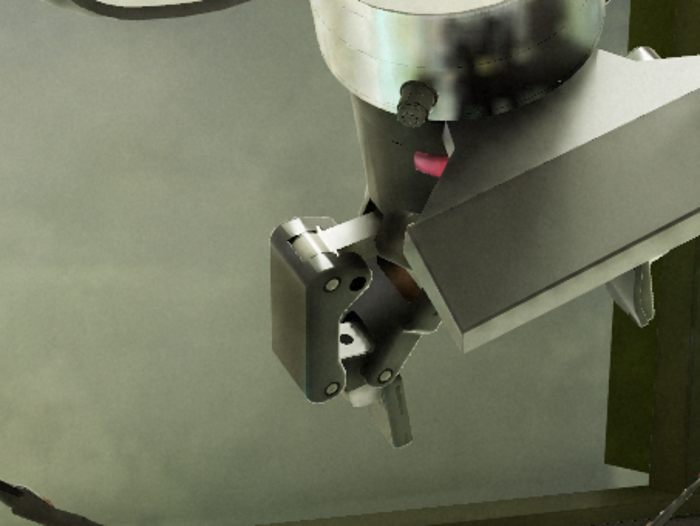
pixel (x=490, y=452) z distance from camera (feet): 11.1
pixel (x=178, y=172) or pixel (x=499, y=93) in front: pixel (x=499, y=93)
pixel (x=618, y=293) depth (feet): 4.5
